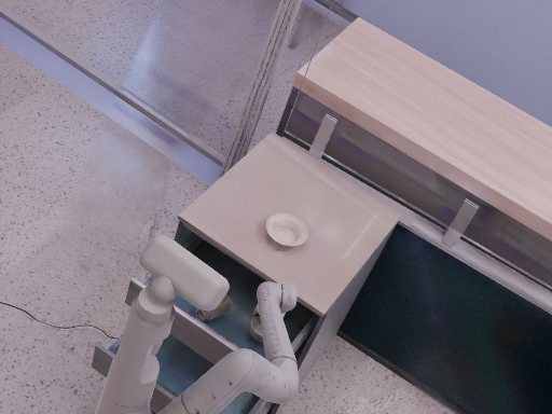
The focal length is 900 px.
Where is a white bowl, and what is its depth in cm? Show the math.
Location: (279, 222)
Edge pixels: (266, 229), (307, 229)
Apparent size = 307 - 266 = 41 px
True size: about 15.1 cm
Distance from the camera = focal length * true size / apparent size = 900 * 15.1 / 41 = 331.5 cm
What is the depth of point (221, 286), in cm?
228.9
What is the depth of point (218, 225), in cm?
314.9
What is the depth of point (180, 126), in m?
4.676
